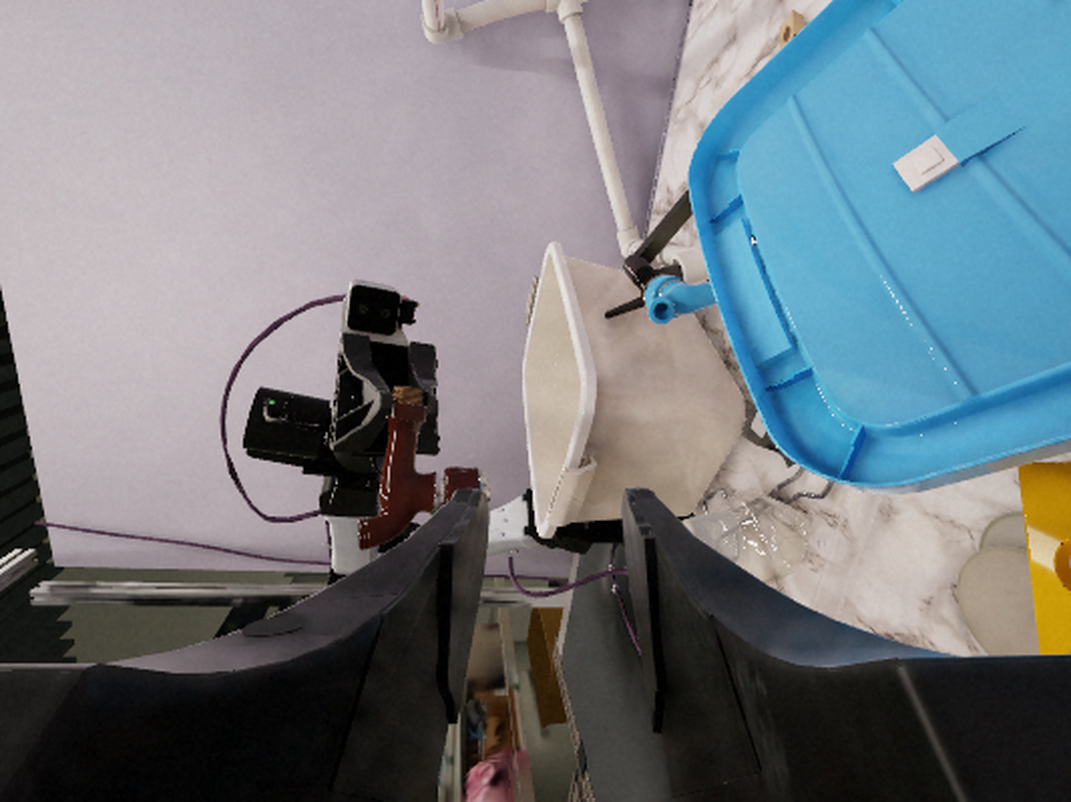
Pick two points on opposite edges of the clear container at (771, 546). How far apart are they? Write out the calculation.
True span ≈ 6.7 cm
Endpoints: (756, 492), (781, 578)
Apparent span = √((781 − 756)² + (578 − 492)²) = 90 px
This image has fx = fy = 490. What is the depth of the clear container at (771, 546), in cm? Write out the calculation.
Depth = focal length × true span ÷ apparent span = 490 × 6.7 ÷ 90 = 36.5 cm
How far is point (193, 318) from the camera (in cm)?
77.7
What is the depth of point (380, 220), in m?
0.781
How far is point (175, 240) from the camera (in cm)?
73.8
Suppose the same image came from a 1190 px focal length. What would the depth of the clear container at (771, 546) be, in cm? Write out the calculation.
Depth = focal length × true span ÷ apparent span = 1190 × 6.7 ÷ 90 = 88.6 cm
